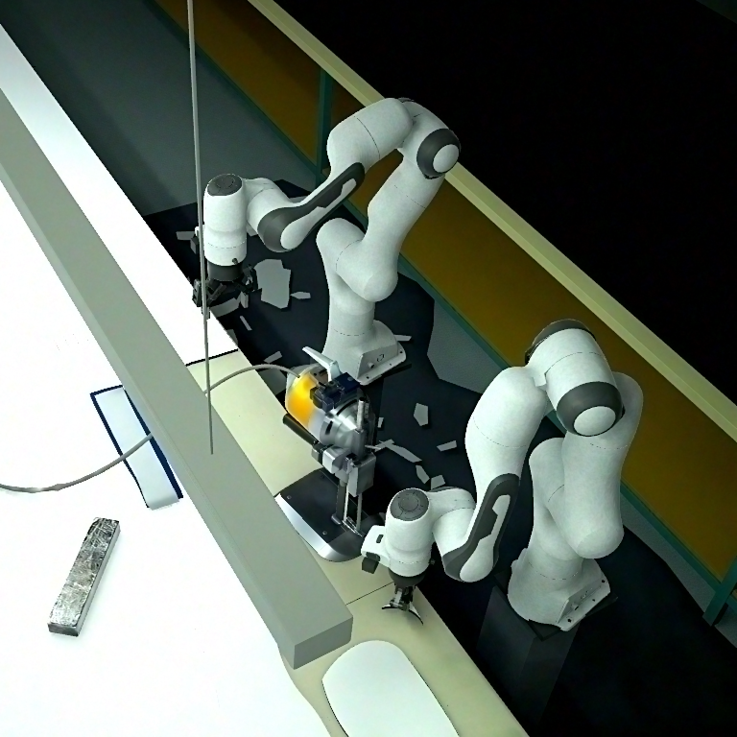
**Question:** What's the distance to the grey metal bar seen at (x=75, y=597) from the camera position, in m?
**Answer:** about 1.99 m

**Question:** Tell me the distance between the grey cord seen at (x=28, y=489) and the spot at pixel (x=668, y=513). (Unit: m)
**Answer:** about 1.94 m

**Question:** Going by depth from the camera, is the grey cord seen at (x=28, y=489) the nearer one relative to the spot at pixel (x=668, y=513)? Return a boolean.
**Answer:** true

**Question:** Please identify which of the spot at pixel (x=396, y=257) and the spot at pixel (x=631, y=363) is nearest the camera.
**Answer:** the spot at pixel (x=396, y=257)

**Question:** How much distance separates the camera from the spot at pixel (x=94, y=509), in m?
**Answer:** about 2.19 m

